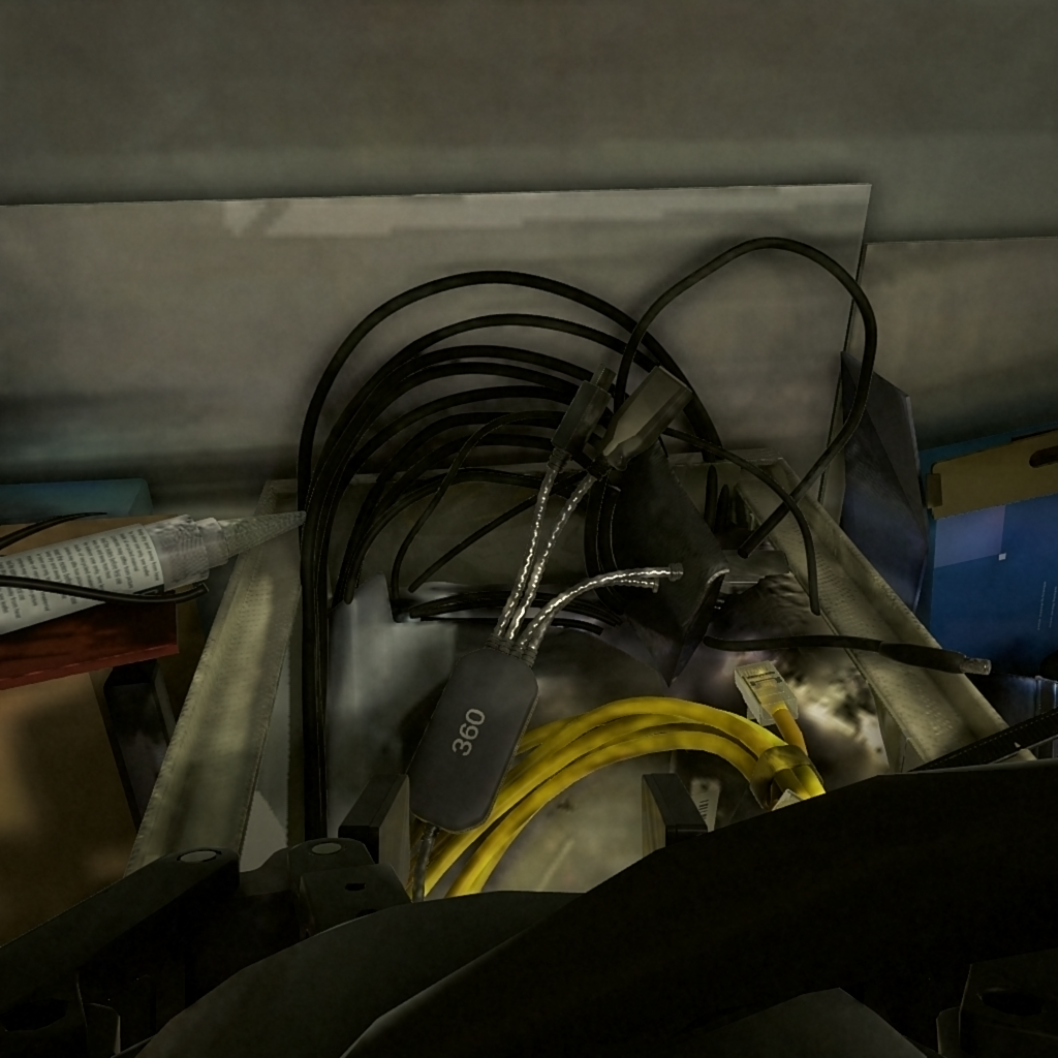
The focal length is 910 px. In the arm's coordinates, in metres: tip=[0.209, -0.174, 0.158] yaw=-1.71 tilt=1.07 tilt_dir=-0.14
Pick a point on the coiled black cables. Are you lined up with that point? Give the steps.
Coiled black cables: at (349, 431)
Spot straight below the gripper: below the image
Error right in the image ≈ -0.062 m
Error up in the image ≈ 0.161 m
Image right, in the arm's axes = (cos(yaw), sin(yaw)) = (cos(-1.71), sin(-1.71)) = (-0.139, -0.990)
Image up, in the arm's axes = (-sin(yaw), cos(yaw)) = (0.990, -0.139)
Move = error right × image right + error up × image up = -0.062 × (-0.139, -0.990) + 0.161 × (0.990, -0.139) = (0.168, 0.039) m
Target = tip + move = (0.209, -0.174) + (0.168, 0.039) = (0.377, -0.135) m
Distance to move = √(0.168² + 0.039²) = 0.172 m
Lined up (within 0.02 m)? 0.172 ≥ 0.02, so no
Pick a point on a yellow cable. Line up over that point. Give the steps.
Yellow cable: at (632, 718)
Spot straight below the gripper: below the image
Error right in the image ≈ 0.034 m
Error up in the image ≈ 0.076 m
Image right, in the arm's axes = (cos(yaw), sin(yaw)) = (cos(-1.71), sin(-1.71)) = (-0.139, -0.990)
Image up, in the arm's axes = (-sin(yaw), cos(yaw)) = (0.990, -0.139)
Move = error right × image right + error up × image up = 0.034 × (-0.139, -0.990) + 0.076 × (0.990, -0.139) = (0.071, -0.044) m
Target = tip + move = (0.209, -0.174) + (0.071, -0.044) = (0.280, -0.218) m
Distance to move = √(0.071² + (-0.044)²) = 0.084 m
Lined up to begin with (within 0.02 m)? 0.084 ≥ 0.02, so no
